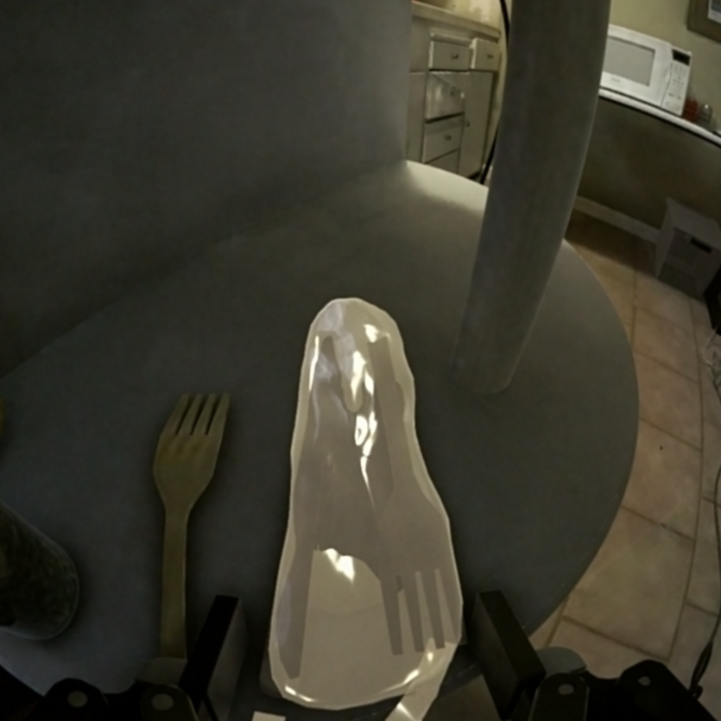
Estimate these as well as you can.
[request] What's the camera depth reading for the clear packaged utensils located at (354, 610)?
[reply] Depth: 99 mm.
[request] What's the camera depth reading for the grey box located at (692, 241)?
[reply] Depth: 1206 mm.
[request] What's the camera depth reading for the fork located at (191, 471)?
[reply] Depth: 127 mm.
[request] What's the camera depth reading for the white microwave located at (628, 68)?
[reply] Depth: 1010 mm.
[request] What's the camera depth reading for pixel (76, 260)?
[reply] Depth: 181 mm.
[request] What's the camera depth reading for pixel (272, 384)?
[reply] Depth: 176 mm.
